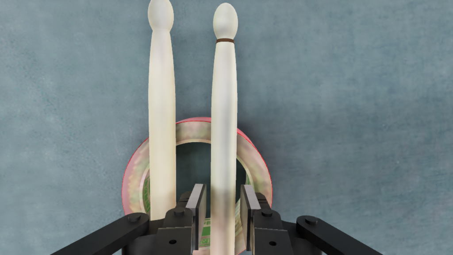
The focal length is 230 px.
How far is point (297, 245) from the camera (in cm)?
9.9
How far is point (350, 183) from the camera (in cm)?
20.5
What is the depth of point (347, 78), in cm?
19.5
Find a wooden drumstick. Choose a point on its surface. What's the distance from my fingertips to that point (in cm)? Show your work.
Where the fingertips would meet: at (223, 203), depth ≈ 14.6 cm
Wooden drumstick: at (159, 168), depth ≈ 14.2 cm
Ahead = object depth − fingertip depth = 14.2 − 14.6 = -0.4 cm
Right of the fingertips ≈ -3.9 cm
Down from the fingertips ≈ -2.2 cm
Total distance = √(ahead² + right² + down²) = √((-0.4)² + (-3.9)² + (-2.2)²) = 4.5 cm
